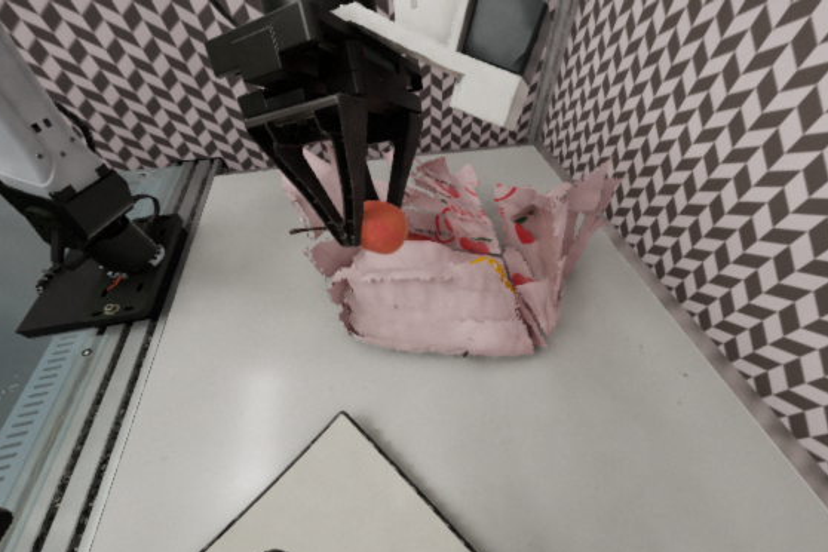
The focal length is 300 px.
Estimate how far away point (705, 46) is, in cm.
37.6
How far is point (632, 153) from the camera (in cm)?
50.5
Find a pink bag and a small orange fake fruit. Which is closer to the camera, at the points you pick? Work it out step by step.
Pink bag: pixel (420, 284), depth ~ 33.6 cm
Small orange fake fruit: pixel (385, 218), depth ~ 18.1 cm
Compare the depths: 18.1 < 33.6
Closer to the camera: small orange fake fruit
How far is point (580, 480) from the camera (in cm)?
31.4
